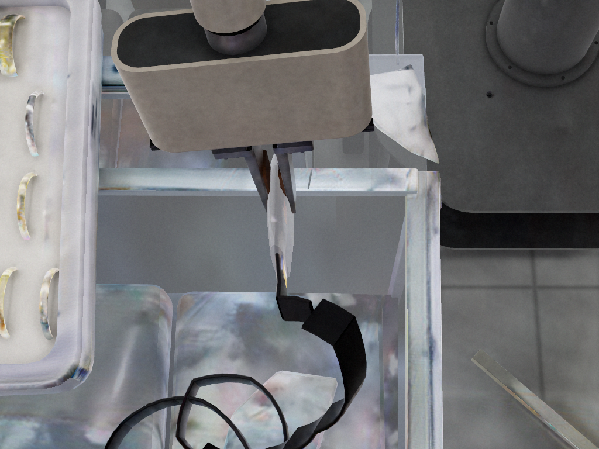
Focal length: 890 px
> For the white crumpled cloth near 409,120 and the dark belt near 347,353, whose distance to the camera is larger? Answer in a sentence.
It's the white crumpled cloth.
> Estimate depth: the surface at 575,89. Tell me briefly.
Somewhere near 1.49 meters.
> Which is further off, the gold bangle near 22,218 or the surface at 275,118? Answer in a sentence.
The gold bangle near 22,218 lies farther out.
> Guess how far the surface at 595,71 is from the lens. Answer in a sentence.
It's 1.50 meters away.
> How much distance separates the camera from the surface at 457,178? Answer in a sentence.
That's 1.45 meters.
> Tell me the distance between the camera and the grey metal bar near 547,417. Answer in a sentence.
It's roughly 1.66 meters from the lens.
> The surface at 509,154 or the surface at 74,308, which one's closer? Tell me briefly.
Should be the surface at 74,308.
> What distance is there between the gold bangle near 22,218 and the surface at 509,154? Tell me briefly.
Best guess: 0.89 meters.
